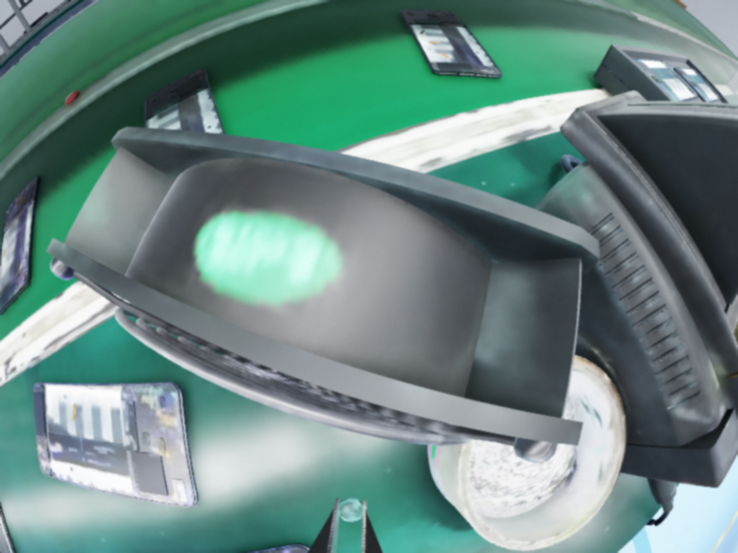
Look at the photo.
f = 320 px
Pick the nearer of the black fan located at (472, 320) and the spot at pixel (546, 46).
The black fan located at (472, 320)
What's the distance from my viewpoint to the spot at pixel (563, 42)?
About 31.0 centimetres
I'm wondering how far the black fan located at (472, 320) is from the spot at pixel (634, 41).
About 81.0 centimetres
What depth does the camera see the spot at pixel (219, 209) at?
About 5.2 centimetres
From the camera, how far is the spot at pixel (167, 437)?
About 13.9 centimetres
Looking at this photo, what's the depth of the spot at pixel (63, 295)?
About 16.8 centimetres
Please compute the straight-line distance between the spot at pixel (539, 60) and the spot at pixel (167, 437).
About 49.1 centimetres
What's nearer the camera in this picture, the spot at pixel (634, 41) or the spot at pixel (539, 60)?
The spot at pixel (539, 60)
